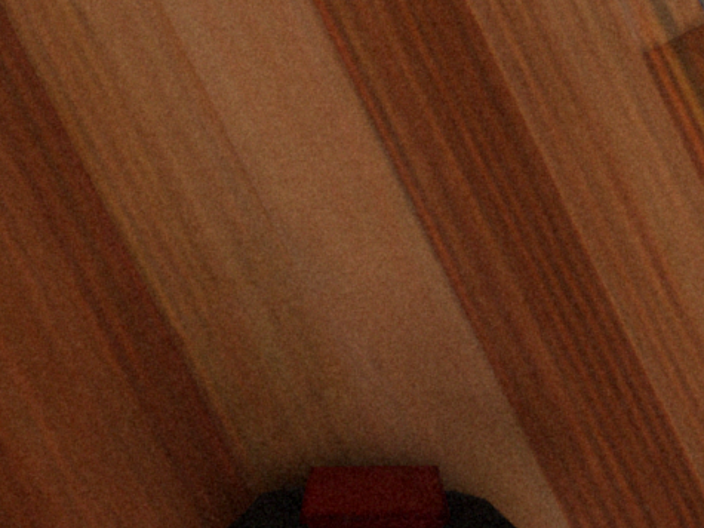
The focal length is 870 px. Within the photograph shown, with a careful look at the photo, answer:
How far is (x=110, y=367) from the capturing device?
0.197 m

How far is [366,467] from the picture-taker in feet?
0.632

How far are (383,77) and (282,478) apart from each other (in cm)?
9.3

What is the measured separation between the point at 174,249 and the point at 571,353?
0.093 meters

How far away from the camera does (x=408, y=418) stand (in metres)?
0.198

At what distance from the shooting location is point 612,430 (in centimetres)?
19.9

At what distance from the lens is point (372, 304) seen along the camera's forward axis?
0.196 metres

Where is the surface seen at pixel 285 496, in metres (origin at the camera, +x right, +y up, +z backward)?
(-0.014, -0.048, -0.183)

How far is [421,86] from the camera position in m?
0.192

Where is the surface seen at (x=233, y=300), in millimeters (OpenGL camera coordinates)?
(-27, -8, -196)

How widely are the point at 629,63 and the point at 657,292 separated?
0.171ft

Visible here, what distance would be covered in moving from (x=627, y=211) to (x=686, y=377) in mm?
40

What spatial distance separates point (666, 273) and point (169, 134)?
0.380 feet

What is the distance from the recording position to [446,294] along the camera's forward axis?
7.73 inches

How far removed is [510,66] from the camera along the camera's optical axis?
192mm

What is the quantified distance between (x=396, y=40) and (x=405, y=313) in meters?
0.061

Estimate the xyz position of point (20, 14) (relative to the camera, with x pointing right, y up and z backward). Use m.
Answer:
(-0.073, 0.055, -0.191)

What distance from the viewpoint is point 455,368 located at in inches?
7.78
